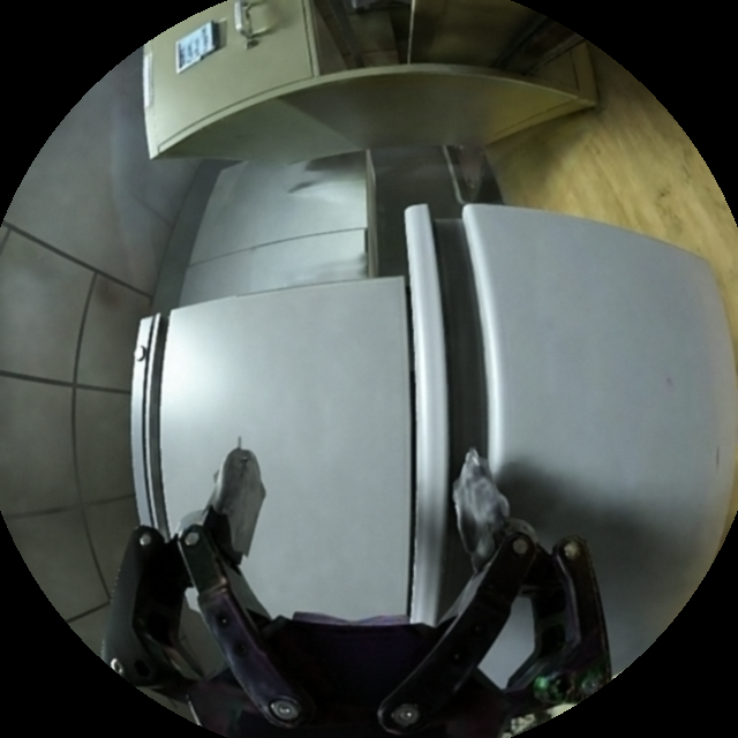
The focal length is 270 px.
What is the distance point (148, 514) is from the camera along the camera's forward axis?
22.2 centimetres

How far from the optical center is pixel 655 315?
0.099 metres

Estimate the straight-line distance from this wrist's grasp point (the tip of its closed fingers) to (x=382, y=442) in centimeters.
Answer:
8.7

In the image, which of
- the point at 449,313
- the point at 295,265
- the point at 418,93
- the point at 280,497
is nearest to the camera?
the point at 449,313

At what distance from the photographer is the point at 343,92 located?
0.268 meters

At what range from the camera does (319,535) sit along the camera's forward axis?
0.194 m

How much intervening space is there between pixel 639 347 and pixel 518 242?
0.308ft

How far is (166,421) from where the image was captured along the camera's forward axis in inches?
9.21

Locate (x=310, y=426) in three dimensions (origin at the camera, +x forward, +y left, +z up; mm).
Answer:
(210, 46, -45)

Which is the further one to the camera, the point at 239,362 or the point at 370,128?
the point at 370,128

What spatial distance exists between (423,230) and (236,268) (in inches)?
36.79

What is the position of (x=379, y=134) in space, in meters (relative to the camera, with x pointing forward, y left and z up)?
(0.572, -0.031, 0.668)

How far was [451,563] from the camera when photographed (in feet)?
0.368

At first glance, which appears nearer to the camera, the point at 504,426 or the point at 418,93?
the point at 504,426

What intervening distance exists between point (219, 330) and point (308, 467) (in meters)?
0.157

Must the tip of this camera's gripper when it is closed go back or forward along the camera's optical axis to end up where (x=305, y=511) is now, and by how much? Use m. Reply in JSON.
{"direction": "forward", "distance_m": 0.083}

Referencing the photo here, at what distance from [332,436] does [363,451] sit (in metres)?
0.027

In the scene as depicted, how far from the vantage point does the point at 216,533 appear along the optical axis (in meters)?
0.066

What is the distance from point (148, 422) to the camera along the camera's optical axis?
0.239 metres

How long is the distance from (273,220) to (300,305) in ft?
2.824

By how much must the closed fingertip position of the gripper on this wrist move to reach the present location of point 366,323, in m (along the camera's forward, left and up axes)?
(0.100, -0.002, 0.072)

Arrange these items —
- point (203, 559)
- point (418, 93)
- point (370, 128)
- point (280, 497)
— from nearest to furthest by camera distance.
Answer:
point (203, 559) → point (280, 497) → point (418, 93) → point (370, 128)

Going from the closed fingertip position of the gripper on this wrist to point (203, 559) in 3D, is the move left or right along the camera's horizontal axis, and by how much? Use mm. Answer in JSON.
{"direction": "left", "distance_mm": 44}

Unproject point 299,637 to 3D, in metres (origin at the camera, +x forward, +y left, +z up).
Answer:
(0.043, 0.018, -0.067)

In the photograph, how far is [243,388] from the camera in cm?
22.4

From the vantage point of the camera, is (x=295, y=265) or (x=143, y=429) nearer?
(x=143, y=429)

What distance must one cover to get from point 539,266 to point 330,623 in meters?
0.168
